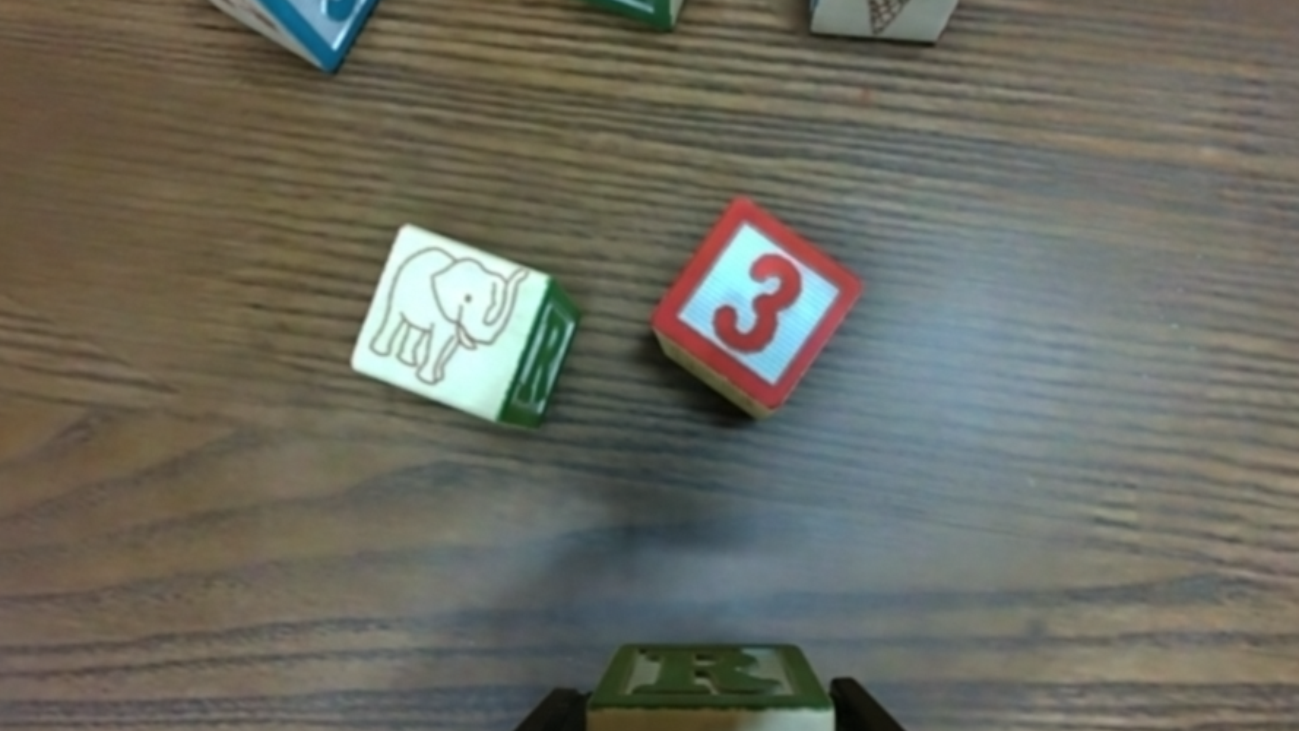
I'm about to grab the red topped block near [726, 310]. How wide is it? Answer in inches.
Probably around 1.2 inches.
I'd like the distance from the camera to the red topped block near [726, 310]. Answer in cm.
Estimated at 12.1 centimeters.
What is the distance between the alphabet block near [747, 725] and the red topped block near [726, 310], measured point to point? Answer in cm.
I get 7.5 centimeters.
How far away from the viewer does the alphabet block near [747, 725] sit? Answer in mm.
The depth is 74 millimeters.
